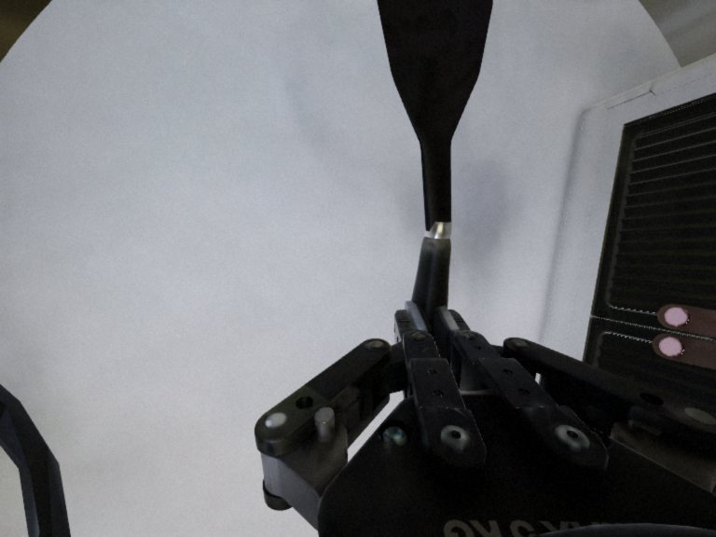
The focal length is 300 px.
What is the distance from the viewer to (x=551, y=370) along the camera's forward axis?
10.1 centimetres

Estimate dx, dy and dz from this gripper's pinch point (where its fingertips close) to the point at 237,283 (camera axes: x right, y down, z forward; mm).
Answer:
(-130, -16, 65)

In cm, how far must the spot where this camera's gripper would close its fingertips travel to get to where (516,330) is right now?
21.8

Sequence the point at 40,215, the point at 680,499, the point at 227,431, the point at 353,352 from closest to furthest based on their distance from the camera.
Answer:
1. the point at 680,499
2. the point at 353,352
3. the point at 40,215
4. the point at 227,431

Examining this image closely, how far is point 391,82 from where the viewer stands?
26.6 centimetres

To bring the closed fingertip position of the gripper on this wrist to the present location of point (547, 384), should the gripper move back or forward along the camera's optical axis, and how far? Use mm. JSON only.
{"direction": "back", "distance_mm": 65}

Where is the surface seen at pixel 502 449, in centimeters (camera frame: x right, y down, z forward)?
(3.5, 4.4, 7.2)

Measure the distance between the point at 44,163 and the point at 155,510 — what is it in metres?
0.26

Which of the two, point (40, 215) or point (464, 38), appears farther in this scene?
point (40, 215)

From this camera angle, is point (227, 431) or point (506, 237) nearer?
point (227, 431)

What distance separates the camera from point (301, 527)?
0.26 metres

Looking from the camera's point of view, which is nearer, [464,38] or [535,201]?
[464,38]

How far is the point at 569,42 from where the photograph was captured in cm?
33.3

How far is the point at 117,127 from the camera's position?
7.97 inches

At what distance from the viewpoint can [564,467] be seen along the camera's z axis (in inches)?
2.41

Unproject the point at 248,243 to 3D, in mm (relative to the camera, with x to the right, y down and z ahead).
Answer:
(-86, -19, 234)

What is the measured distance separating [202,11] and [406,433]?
0.29m

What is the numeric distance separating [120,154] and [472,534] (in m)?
0.27

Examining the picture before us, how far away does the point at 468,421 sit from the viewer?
0.228 feet

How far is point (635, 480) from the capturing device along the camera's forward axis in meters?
0.06

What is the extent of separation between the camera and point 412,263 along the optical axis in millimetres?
283

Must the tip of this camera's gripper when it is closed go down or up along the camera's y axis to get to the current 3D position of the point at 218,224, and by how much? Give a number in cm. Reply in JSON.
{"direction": "up", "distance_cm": 6.2}

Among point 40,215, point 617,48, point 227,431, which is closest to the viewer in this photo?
point 40,215

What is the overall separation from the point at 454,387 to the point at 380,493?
34 mm

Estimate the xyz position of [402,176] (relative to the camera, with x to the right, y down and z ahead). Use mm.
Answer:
(41, -85, 274)

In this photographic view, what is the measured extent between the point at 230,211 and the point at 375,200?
0.12m

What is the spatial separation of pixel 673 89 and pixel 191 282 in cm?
44.2
